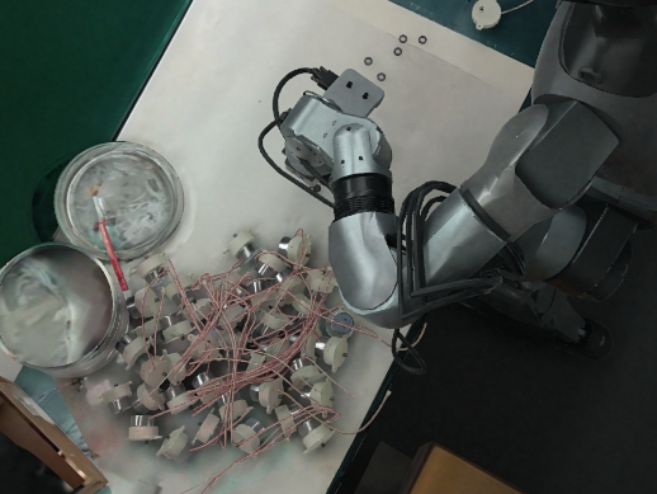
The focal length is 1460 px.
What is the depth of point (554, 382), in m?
2.264
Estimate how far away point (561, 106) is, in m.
1.239
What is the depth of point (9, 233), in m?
1.609
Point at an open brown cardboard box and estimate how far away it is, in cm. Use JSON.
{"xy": [66, 457], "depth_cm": 145.1}
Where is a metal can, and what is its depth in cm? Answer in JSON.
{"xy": [65, 286], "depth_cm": 151.6}
